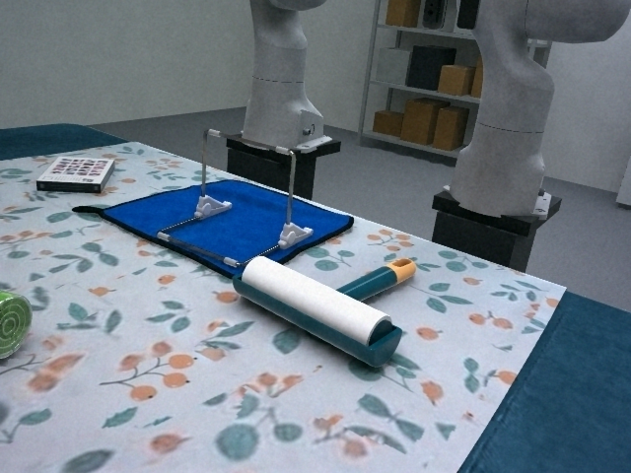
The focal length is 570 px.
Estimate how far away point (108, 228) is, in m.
0.77
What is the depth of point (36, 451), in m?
0.40
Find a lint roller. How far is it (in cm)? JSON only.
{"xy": [356, 320], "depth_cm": 52.4}
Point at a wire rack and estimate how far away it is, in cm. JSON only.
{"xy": [287, 234], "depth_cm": 74.5}
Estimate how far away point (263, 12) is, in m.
1.15
